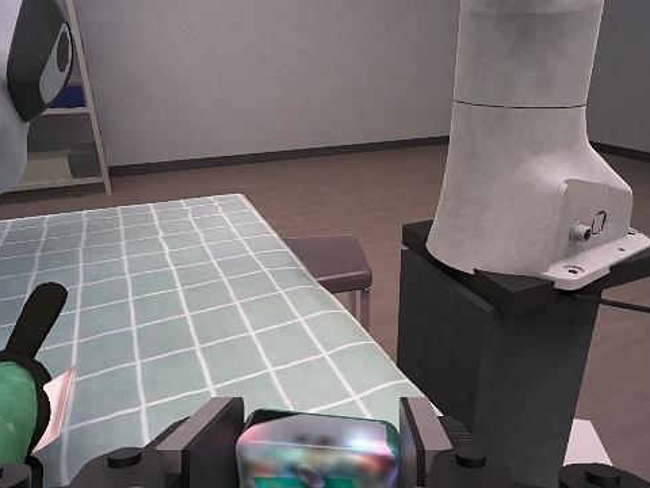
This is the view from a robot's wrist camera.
range the point at 50,19 to the point at 90,232 (centimeters) ... 24.9
the point at 50,19 depth from viewpoint (centimeters) ... 38.4
viewer distance to the point at 180,227 (centimeters) ... 57.7
3D dist the point at 597,232 to the point at 471,233 (centimeters) ... 12.4
nearest to cam (the point at 597,232|the point at 77,365) ... point at 77,365
nearer to lens (the point at 471,233 / the point at 90,232) ... point at 471,233
